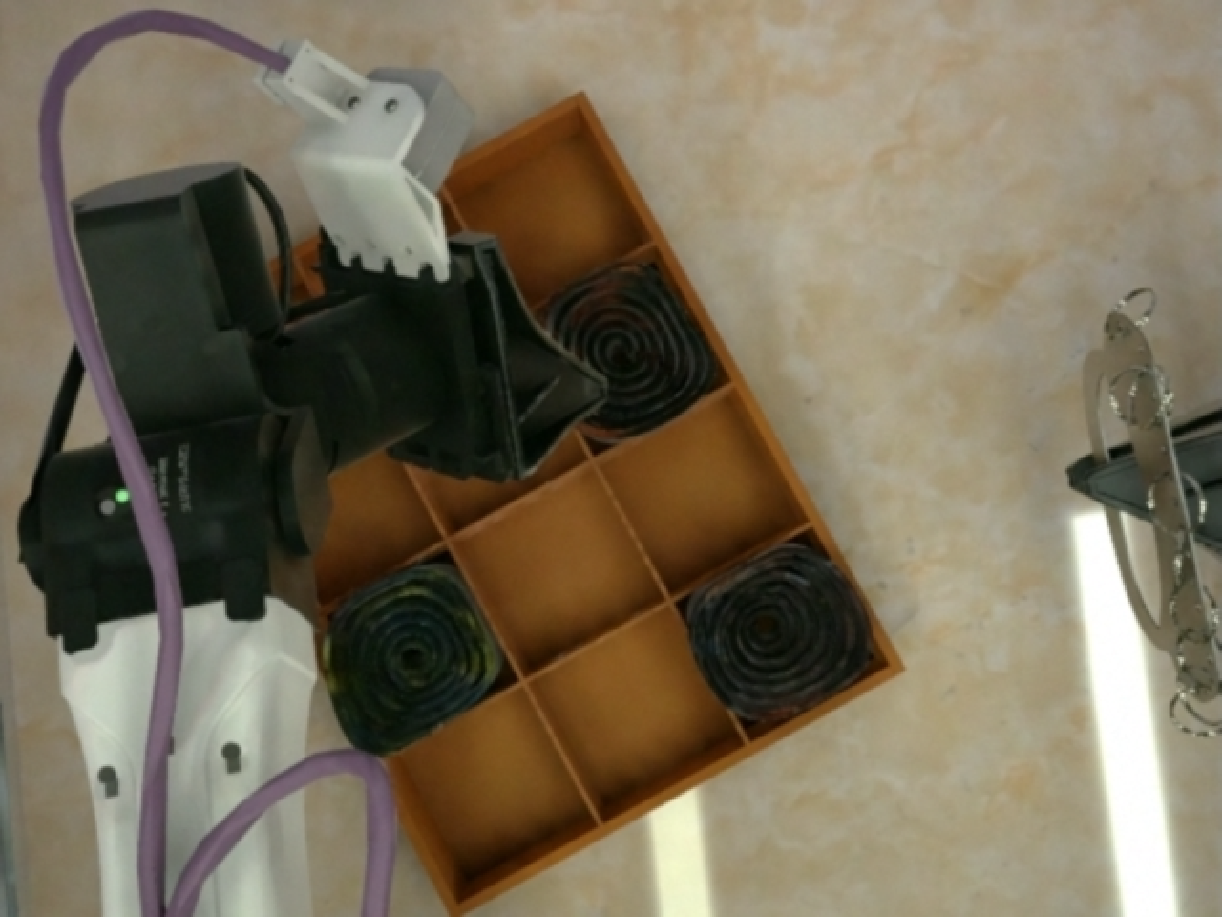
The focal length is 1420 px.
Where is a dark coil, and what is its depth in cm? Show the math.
Location: (638, 308)
Endpoints: (585, 275), (662, 427)
Span in pixels = sqrt((662 - 585)**2 + (427 - 275)**2) = 170 px
Real span ~ 8.7 cm
Depth = focal length * real span / span in pixels = 1420 * 8.7 / 170 = 72.7 cm
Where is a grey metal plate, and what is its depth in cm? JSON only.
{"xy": [1171, 541], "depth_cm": 52.5}
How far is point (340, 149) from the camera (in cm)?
51.6
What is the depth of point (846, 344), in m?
0.787
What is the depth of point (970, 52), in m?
0.795
